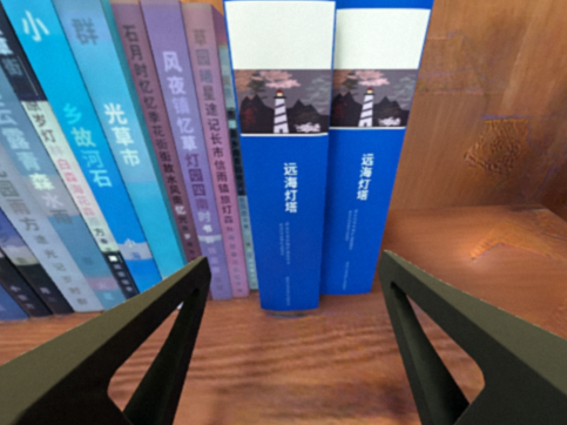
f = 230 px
What is the distance between the paperback @ x=94, y=17 and point x=4, y=159, measured point to point? Answer: Approximately 3.9 in.
Point x=4, y=159 is how far from the camera? Answer: Approximately 5.6 in.
Is it the case that the paperback @ x=94, y=17 lies farther from the camera than point x=207, y=304? Answer: No.
In the actual world, point x=85, y=103 is how far from point x=350, y=108? Answer: Approximately 5.5 in.
Is the distance from the camera to point x=215, y=254 greater than the distance to point x=254, y=115? Answer: Yes.
If you stretched a string from point x=254, y=115 straight to point x=283, y=49, how long would it be? Answer: Approximately 1.3 in.
